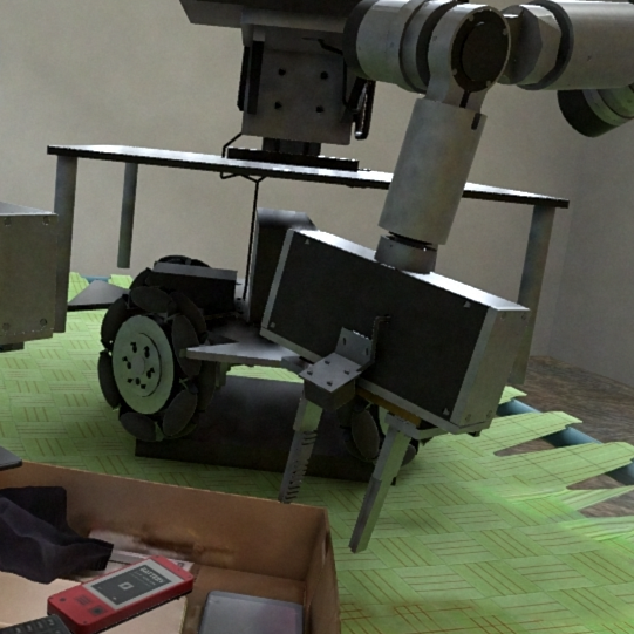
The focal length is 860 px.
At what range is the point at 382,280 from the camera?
53.4cm

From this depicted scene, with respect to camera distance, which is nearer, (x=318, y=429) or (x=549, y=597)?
(x=549, y=597)

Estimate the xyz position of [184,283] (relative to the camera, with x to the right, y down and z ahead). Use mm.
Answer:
(-164, -42, 1043)

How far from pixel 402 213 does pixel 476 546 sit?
0.452 meters

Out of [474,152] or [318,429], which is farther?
[318,429]

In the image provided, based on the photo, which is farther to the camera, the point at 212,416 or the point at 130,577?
the point at 212,416

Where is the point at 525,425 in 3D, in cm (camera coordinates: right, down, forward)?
(27.6, 14.6, 120.0)

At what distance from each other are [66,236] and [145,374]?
0.191 metres

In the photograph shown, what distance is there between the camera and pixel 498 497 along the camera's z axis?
99.7cm

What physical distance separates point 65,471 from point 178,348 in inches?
7.70

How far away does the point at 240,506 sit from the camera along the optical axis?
0.741m

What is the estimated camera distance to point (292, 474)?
598mm

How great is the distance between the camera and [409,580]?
0.770 metres

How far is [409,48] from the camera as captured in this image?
52.3 cm

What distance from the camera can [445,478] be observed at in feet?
3.392

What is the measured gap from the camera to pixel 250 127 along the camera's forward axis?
1.092m

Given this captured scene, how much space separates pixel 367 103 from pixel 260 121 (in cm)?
14.1
